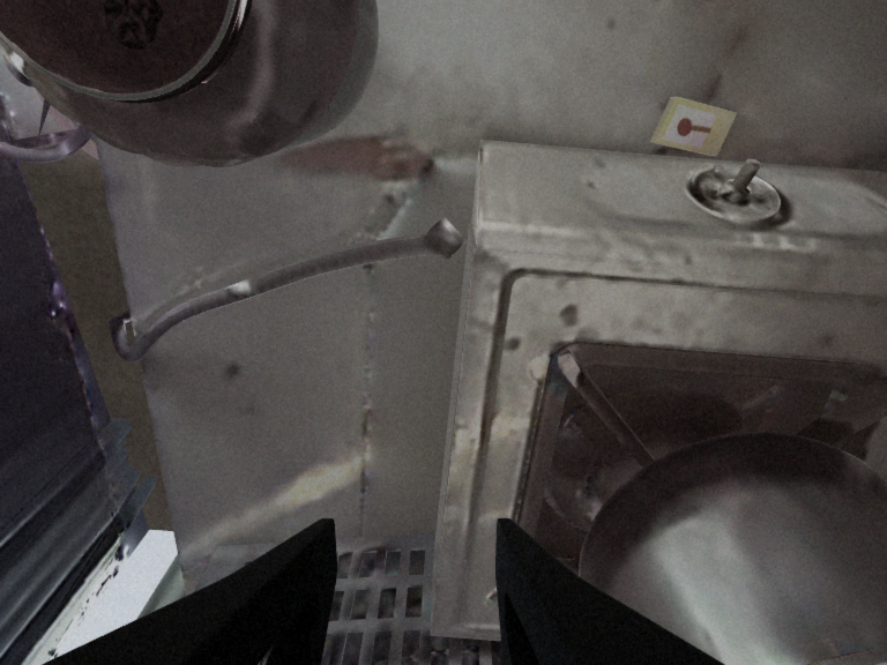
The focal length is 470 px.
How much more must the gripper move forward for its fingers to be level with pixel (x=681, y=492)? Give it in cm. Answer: 11.3 cm
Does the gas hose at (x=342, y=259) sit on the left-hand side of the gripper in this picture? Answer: yep
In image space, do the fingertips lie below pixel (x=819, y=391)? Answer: yep
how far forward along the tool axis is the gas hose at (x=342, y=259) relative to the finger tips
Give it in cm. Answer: 19.3 cm
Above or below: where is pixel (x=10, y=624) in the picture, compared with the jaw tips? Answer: below
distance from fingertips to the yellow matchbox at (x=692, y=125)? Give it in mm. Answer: 354 mm
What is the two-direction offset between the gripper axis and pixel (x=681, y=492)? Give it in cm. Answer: 12.0 cm right, then 5.9 cm down
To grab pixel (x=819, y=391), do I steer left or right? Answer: right
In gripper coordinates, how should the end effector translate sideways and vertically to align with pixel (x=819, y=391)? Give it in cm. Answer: 27.2 cm right, then 5.2 cm down
